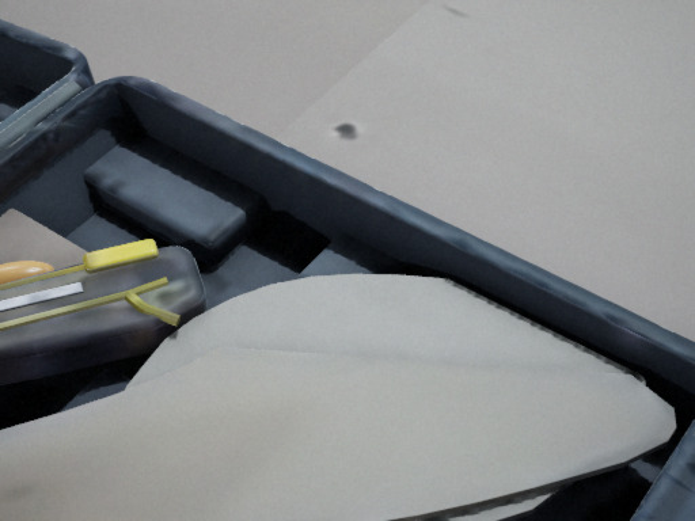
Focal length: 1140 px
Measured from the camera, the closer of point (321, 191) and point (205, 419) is point (205, 419).
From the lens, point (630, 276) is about 43.5 centimeters away.
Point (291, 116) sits 54.9 centimeters from the camera.
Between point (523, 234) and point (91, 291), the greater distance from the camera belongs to point (523, 234).
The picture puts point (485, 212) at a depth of 46.0 centimeters.
